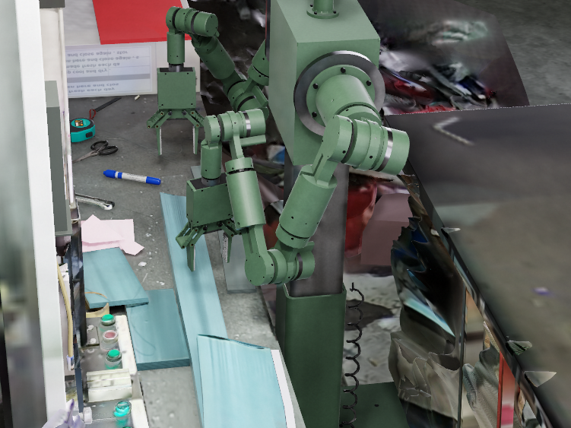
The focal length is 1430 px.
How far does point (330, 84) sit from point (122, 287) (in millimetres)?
637

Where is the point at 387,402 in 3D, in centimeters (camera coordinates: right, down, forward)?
(27.7, 51.2, 387.6)

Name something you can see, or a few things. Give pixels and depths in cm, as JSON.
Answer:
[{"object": "wide blue panel", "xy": [239, 413], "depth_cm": 267.6}, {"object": "red folder", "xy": [111, 19], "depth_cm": 398.3}, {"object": "tape measure", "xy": [81, 126], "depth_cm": 371.7}]

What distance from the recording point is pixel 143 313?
301.9 centimetres

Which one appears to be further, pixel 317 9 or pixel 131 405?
pixel 317 9

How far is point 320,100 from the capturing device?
9.500 feet

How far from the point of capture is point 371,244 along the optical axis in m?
5.027

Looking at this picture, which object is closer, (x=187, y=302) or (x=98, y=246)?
(x=187, y=302)

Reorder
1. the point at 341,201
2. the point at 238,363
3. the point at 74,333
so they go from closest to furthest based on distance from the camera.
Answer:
the point at 74,333
the point at 238,363
the point at 341,201

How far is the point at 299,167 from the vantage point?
3162mm

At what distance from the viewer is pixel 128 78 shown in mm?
3931

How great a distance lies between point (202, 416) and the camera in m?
2.691

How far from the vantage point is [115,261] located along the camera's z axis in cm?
319.1

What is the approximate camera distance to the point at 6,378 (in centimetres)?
231.2

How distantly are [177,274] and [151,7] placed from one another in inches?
46.76

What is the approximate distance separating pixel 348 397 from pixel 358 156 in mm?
1316

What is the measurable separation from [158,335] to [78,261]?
32.5 cm

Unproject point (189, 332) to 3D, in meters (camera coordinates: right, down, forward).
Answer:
(-0.197, 0.244, 2.937)
